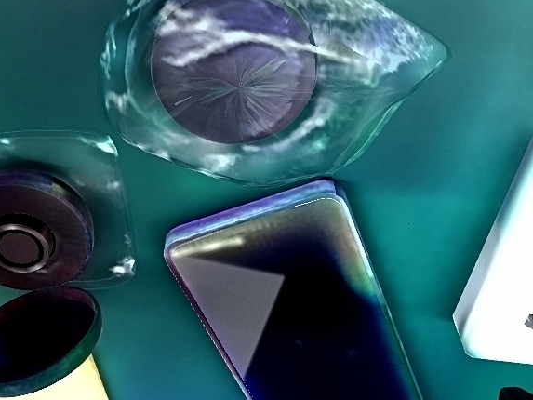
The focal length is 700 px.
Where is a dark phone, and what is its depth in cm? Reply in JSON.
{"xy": [312, 332], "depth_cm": 31.0}
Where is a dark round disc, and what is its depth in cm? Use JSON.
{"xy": [63, 326], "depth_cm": 27.9}
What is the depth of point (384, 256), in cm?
30.2
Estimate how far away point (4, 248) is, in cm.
27.1
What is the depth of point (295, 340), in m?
0.313
